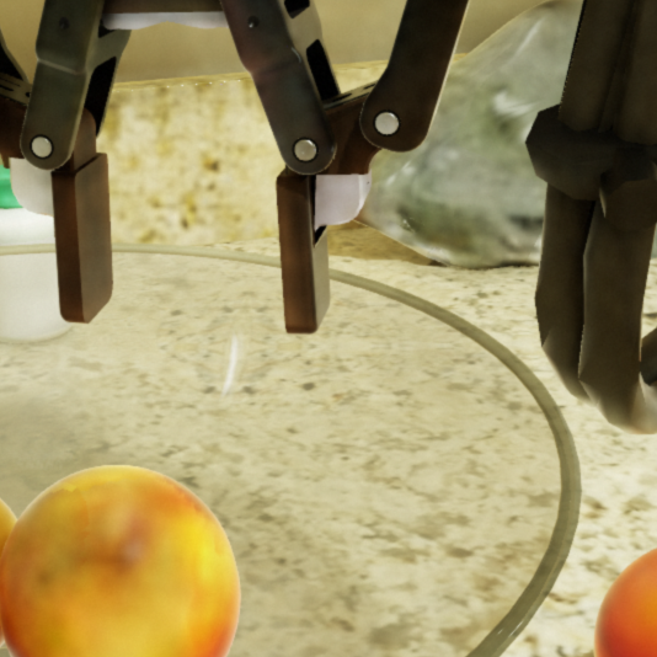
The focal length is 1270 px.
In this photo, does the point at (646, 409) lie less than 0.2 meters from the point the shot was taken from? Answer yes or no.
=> yes
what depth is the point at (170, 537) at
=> around 0.322 meters
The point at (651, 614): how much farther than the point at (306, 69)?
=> around 0.069 meters
